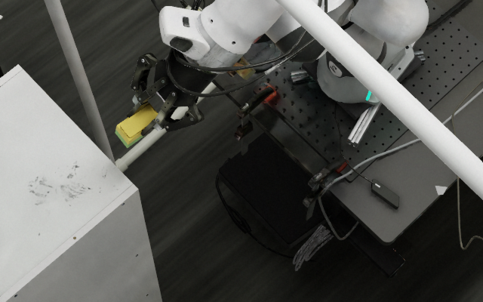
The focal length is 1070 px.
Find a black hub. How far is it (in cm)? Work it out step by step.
Position in the image: (389, 195)
Edge pixels: (371, 184), (399, 204)
Apparent size = √((399 - 371)² + (204 - 184)²) = 34 px
Physical size ≈ 7.3 cm
Depth = focal length · physical size / apparent size = 1070 · 7.3 / 34 = 229.7 cm
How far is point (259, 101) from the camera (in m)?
2.342
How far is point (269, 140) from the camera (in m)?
3.148
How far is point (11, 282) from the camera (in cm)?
169.8
